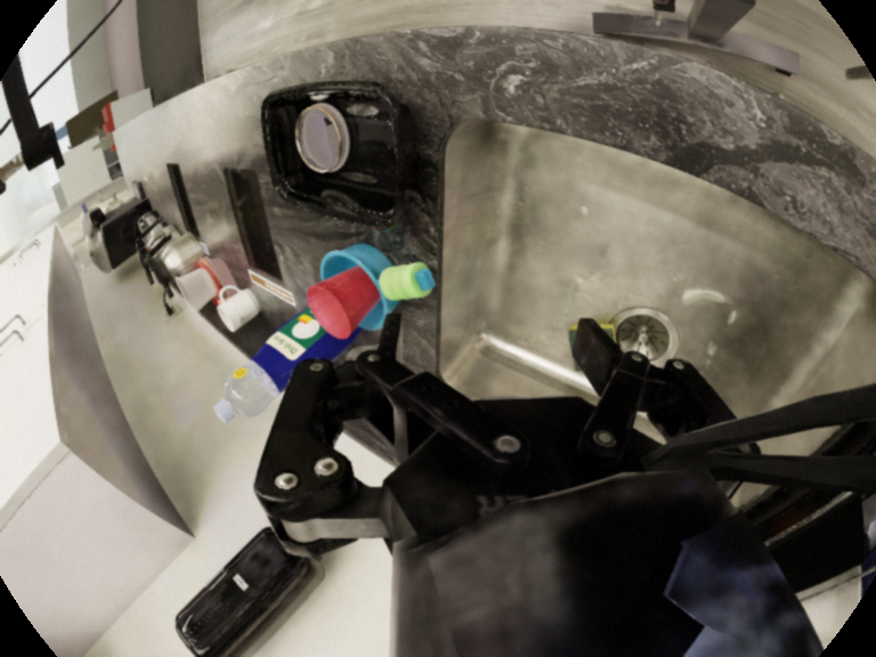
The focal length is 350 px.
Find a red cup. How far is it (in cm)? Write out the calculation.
Position in the image: (327, 298)
Edges: (332, 276), (357, 326)
Size in the image = √((357 - 332)² + (326 - 276)²) = 56 px
Physical size ≈ 6.9 cm
Distance from the camera = focal length × physical size / size in the image = 350 × 6.9 / 56 = 43.1 cm
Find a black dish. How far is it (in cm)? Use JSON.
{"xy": [347, 202], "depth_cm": 36.9}
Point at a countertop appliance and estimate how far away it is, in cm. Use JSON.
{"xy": [106, 234], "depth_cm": 89.0}
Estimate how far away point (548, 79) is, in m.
0.210
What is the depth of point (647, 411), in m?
0.120
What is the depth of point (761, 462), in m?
0.039
